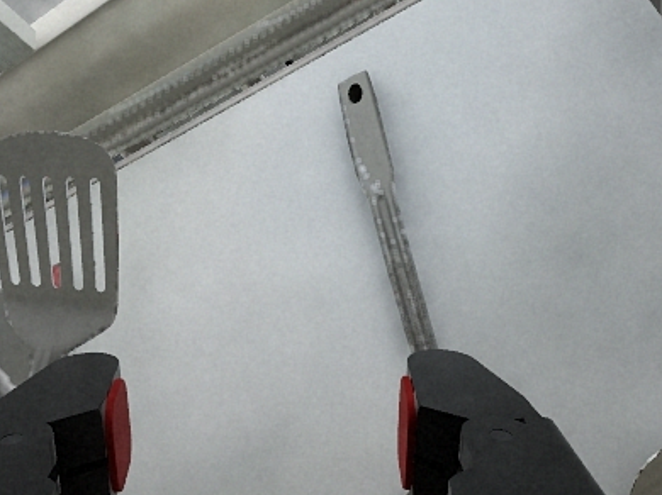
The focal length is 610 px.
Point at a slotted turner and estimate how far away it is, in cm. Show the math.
Pixel: (46, 305)
Edge pixels: (42, 130), (77, 347)
Span in pixels = √((77 - 42)² + (347 - 130)²) = 220 px
Actual span ≈ 10.5 cm
Distance = focal length · actual span / span in pixels = 610 · 10.5 / 220 = 29.1 cm
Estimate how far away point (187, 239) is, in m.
0.434
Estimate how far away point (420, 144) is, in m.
0.367
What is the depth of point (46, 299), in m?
0.310
